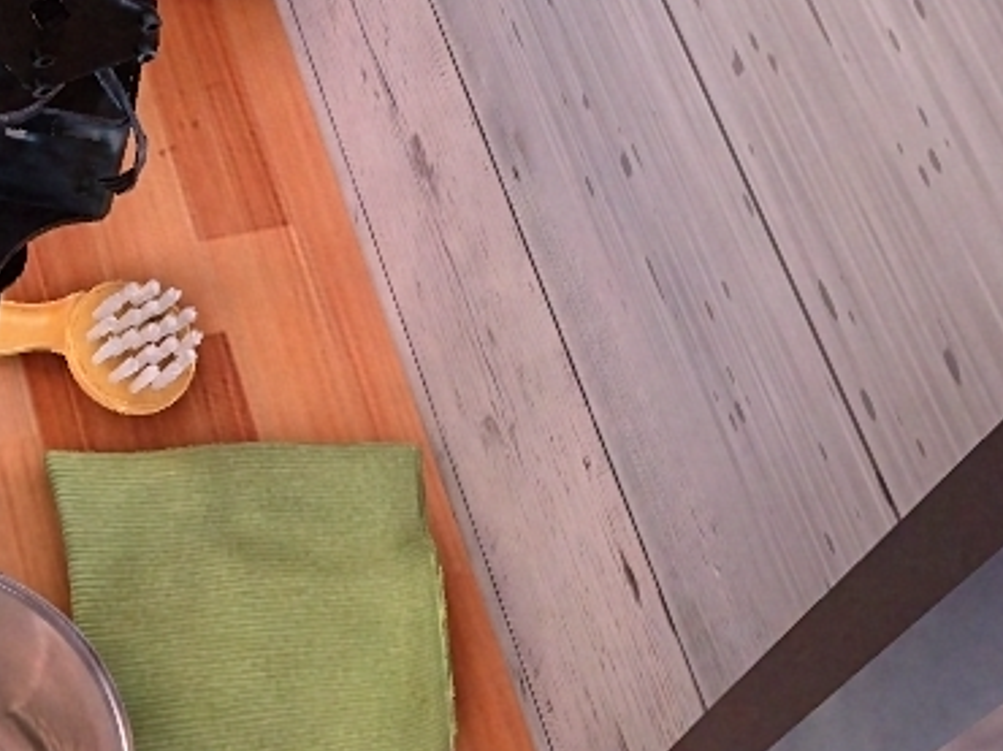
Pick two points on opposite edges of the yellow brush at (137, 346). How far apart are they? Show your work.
Actual span ≈ 5.0 cm
Opposite edges: (33, 303), (194, 370)
Span in pixels = √((194 - 33)² + (370 - 303)²) = 174 px
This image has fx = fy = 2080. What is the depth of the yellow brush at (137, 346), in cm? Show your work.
Distance from the camera = focal length · actual span / span in pixels = 2080 · 5.0 / 174 = 59.8 cm
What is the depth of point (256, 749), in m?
0.543
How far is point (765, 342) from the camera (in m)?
0.403
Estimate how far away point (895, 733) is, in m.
0.361
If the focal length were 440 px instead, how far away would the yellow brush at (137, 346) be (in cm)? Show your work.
Distance from the camera = focal length · actual span / span in pixels = 440 · 5.0 / 174 = 12.6 cm
